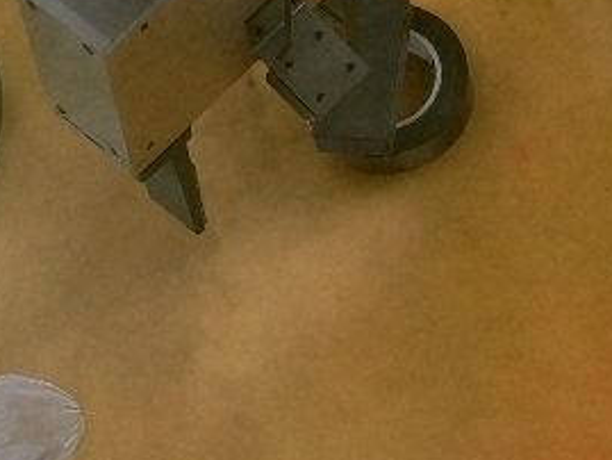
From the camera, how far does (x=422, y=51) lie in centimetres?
130.5

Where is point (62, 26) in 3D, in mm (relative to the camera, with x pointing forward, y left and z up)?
(1069, 81, 68)

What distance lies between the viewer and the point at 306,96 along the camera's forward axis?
114.0 centimetres

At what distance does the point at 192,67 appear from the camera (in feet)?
3.659

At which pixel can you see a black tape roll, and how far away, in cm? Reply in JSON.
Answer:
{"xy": [424, 128], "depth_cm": 127.8}

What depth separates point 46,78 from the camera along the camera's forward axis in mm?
1123

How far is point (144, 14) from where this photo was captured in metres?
1.067

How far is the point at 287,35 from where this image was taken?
1130 millimetres

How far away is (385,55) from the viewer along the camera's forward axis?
1.278 metres

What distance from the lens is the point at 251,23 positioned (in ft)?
3.693
